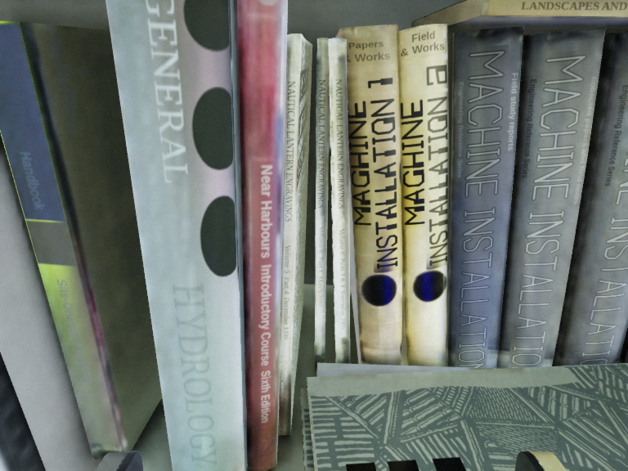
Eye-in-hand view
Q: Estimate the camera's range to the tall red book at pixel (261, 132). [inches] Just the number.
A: 6.5
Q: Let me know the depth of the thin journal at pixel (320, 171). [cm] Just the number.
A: 23.2
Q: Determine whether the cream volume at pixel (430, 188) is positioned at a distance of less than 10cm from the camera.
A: no
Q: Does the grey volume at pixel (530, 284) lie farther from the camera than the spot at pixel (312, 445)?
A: yes
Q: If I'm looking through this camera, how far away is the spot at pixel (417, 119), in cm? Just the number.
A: 22.0
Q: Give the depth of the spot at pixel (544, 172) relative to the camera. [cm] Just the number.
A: 23.0
